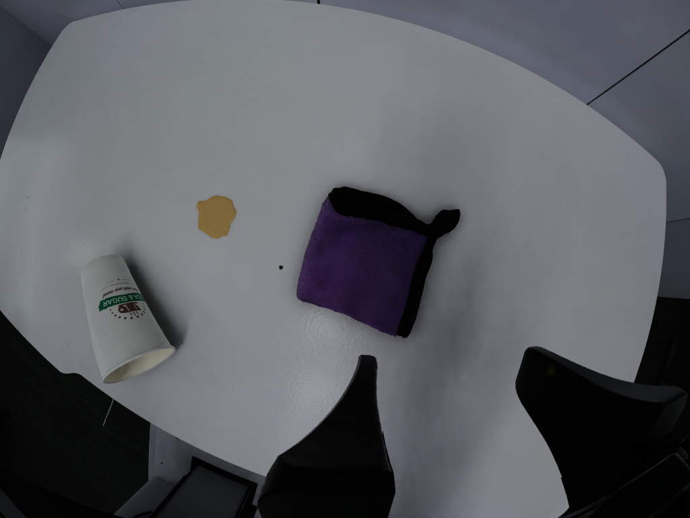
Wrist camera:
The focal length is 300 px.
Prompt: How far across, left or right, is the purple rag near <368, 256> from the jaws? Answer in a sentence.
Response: To line the gripper up with the purple rag near <368, 256>, it needs to move 2.7 cm left.

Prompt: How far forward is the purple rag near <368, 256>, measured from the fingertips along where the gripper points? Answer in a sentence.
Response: The forward offset of the purple rag near <368, 256> from the gripper's fingertips along the gripper's axis is 16.0 cm.

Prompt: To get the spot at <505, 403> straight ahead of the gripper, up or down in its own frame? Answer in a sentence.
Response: To aim directly at the spot at <505, 403>, the end effector must shift, in its own frame, down.

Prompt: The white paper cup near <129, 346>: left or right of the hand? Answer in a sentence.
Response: The lateral correction needed for the white paper cup near <129, 346> is to the left.

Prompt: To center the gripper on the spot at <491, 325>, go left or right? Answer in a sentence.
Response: To bring the tool in line with the spot at <491, 325>, nudge it right.

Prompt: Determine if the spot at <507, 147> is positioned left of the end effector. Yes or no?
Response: No

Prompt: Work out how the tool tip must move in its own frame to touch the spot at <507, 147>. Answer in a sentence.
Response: Measured from the fingertips in the gripper's own frame, the spot at <507, 147> lies 12.9 cm right, 11.9 cm up and 21.1 cm forward.

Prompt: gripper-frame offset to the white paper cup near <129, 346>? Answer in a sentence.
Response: The hand-frame displacement from the fingertips to the white paper cup near <129, 346> is 23.5 cm left, 5.6 cm down and 8.6 cm forward.

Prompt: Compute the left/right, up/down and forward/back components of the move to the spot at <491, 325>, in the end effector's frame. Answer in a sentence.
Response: In the end effector's own frame, reaching the spot at <491, 325> takes a move of 10.2 cm right, 6.3 cm down and 15.9 cm forward.

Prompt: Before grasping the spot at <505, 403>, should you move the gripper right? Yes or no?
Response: Yes

